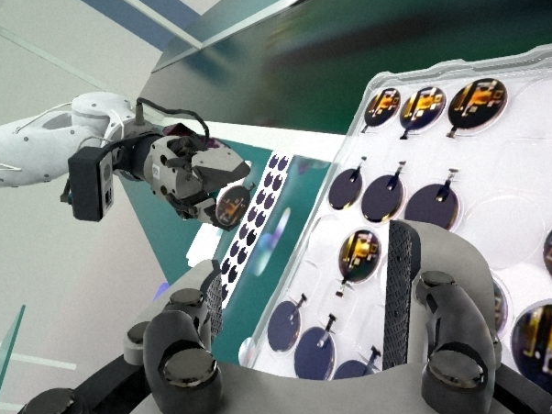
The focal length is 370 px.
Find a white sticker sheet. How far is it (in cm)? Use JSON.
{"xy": [239, 252], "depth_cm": 79.0}
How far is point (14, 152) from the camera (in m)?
0.476
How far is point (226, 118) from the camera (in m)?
1.290
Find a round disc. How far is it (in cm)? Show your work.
Pixel: (236, 204)
Edges: (225, 224), (241, 184)
Size in pixels = √((241 − 225)² + (224 − 184)²) = 43 px
Real size ≈ 4.5 cm
Depth = focal length × real size ÷ size in pixels = 370 × 4.5 ÷ 43 = 38.7 cm
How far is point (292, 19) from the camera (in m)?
1.212
